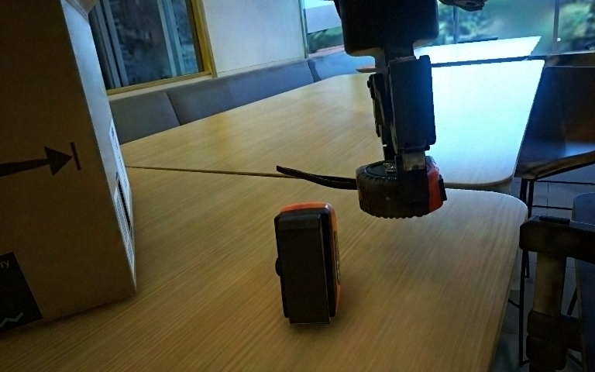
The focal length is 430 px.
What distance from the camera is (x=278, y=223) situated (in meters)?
0.294

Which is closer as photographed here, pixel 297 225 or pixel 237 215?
pixel 297 225

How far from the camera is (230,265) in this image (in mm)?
420

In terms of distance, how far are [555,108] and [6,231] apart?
1.912 meters

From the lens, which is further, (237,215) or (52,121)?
(237,215)

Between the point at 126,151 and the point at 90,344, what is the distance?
75.5 centimetres

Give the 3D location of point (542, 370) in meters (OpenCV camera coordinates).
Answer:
(0.170, 0.128, 0.300)

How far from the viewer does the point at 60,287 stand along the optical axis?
1.170ft

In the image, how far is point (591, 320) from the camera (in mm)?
246

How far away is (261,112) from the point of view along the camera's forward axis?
4.332 feet

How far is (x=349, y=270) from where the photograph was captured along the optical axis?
1.261ft

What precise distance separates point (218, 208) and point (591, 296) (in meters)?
0.424

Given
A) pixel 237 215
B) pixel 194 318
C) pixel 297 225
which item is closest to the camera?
pixel 297 225

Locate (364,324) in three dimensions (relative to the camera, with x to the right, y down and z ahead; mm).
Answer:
(48, 99, 310)

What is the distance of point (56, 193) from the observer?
13.33 inches

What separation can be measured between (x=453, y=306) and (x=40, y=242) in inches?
12.68

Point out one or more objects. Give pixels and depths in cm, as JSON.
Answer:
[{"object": "black measuring tape", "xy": [379, 201], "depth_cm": 33.9}]

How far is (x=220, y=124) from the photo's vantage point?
1212 millimetres
